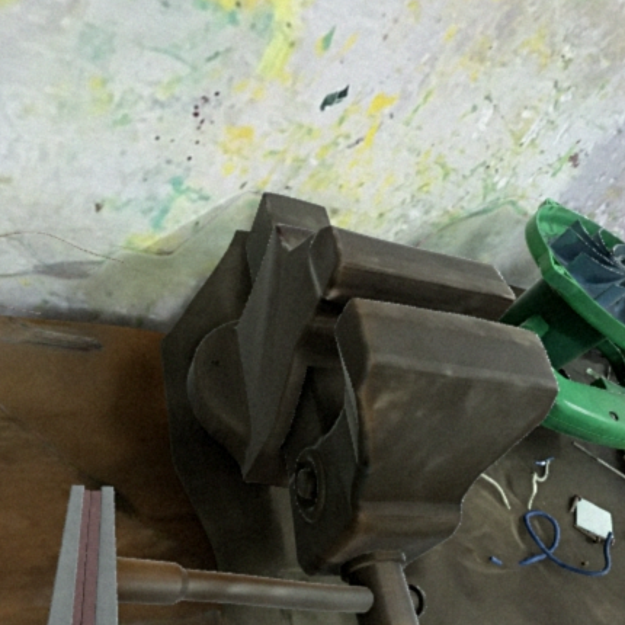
The green fan base housing at (570, 292) is at a depth of 40.4 centimeters.
The depth of the surface at (186, 621) is 24.0 centimeters.
distance from the green fan base housing at (570, 292) to the surface at (617, 513) is roughly 21.9 centimeters
